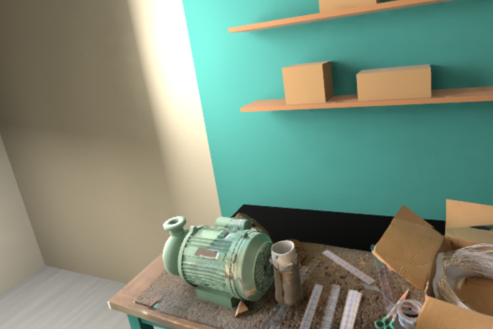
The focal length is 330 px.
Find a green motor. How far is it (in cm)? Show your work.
Position in the image: (217, 275)
Opposite edges: (218, 217), (218, 304)
Size in the image = 304 - 217 = 87 px
Real size ~ 27.5 cm
Depth = focal length * real size / size in the image = 330 * 27.5 / 87 = 104.3 cm
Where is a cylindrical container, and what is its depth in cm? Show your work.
Position in the image: (287, 296)
Opposite edges: (281, 241), (291, 305)
Size in the image = sqrt((291 - 281)**2 + (305 - 241)**2) = 65 px
Real size ~ 18.7 cm
Depth = focal length * real size / size in the image = 330 * 18.7 / 65 = 94.9 cm
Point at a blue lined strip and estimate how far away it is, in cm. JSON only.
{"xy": [331, 310], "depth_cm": 95.6}
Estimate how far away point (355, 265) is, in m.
1.13
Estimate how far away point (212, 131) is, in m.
2.06
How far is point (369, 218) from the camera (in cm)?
178.0
